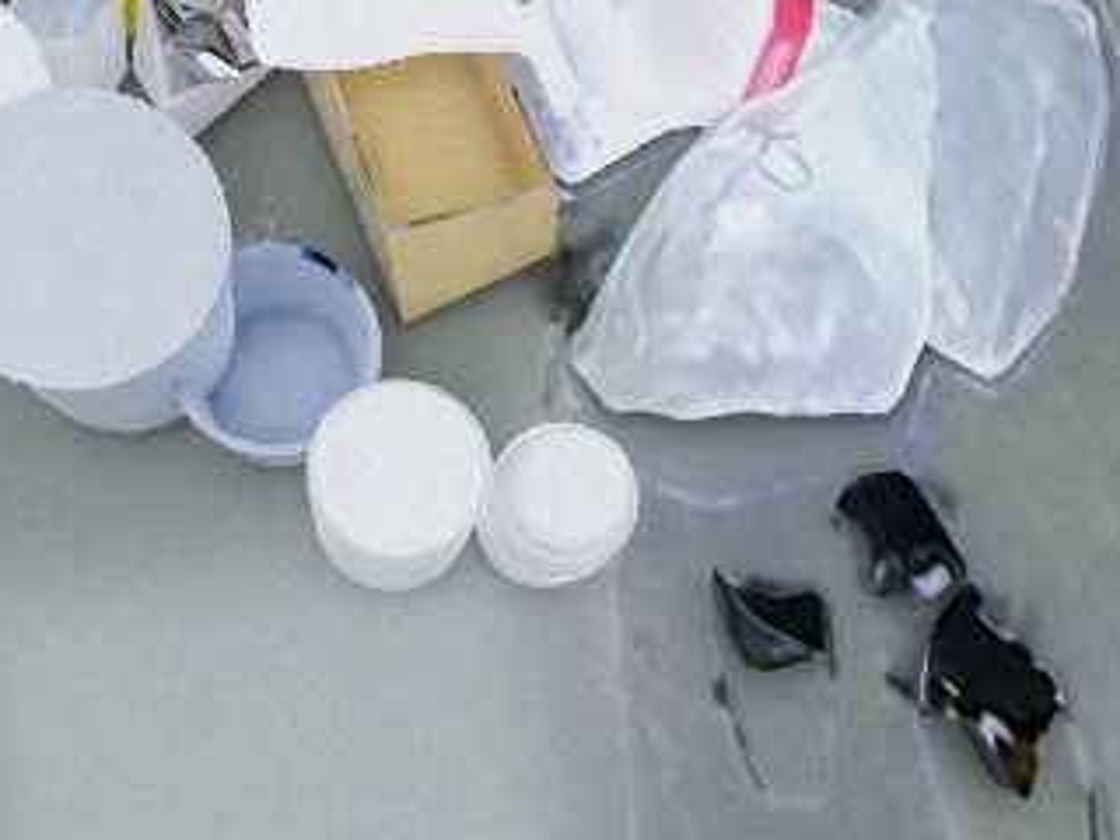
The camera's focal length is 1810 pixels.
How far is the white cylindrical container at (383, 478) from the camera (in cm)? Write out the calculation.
Real size ~ 9.5 cm
Edge pixels: (311, 442), (475, 524)
Size in pixels = sqrt((475 - 311)**2 + (524 - 442)**2) = 183 px
Depth = focal length * real size / size in pixels = 1810 * 9.5 / 183 = 94.0 cm
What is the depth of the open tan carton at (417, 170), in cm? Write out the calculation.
Real size ~ 11.9 cm
Edge pixels: (353, 196), (531, 125)
Size in pixels = sqrt((531 - 353)**2 + (196 - 125)**2) = 192 px
Depth = focal length * real size / size in pixels = 1810 * 11.9 / 192 = 112.2 cm
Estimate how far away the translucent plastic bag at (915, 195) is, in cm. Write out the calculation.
Real size ~ 28.9 cm
Edge pixels: (647, 205), (1091, 189)
Size in pixels = sqrt((1091 - 647)**2 + (205 - 189)**2) = 444 px
Depth = focal length * real size / size in pixels = 1810 * 28.9 / 444 = 117.8 cm
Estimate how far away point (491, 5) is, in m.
1.06
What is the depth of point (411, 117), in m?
1.15
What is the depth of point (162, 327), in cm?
92.5
